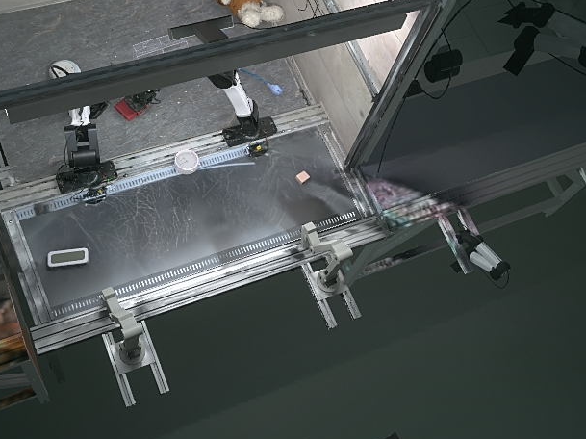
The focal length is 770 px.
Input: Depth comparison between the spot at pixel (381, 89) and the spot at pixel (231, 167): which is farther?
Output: Looks like the spot at pixel (231, 167).
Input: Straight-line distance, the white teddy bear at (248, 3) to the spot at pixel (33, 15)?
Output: roughly 0.82 m
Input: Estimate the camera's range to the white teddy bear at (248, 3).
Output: Approximately 3.02 m.
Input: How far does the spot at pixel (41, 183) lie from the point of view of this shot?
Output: It's 2.67 m away.
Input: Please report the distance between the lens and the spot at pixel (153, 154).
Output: It's roughly 2.78 m from the lens.
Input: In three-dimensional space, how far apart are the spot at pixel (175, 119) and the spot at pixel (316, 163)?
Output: Roughly 0.54 m.
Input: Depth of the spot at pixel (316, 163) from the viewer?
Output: 2.89 m from the camera.
